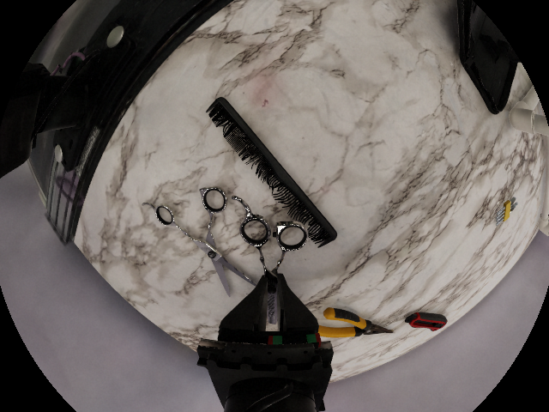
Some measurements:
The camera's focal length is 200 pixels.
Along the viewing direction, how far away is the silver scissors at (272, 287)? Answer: Approximately 177 mm.
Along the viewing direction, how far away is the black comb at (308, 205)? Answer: Approximately 179 mm.
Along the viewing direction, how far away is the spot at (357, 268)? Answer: Approximately 211 mm.
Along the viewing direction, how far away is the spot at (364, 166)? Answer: Approximately 166 mm.
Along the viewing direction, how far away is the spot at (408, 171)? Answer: Approximately 164 mm.
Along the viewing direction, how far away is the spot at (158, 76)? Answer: Approximately 140 mm.
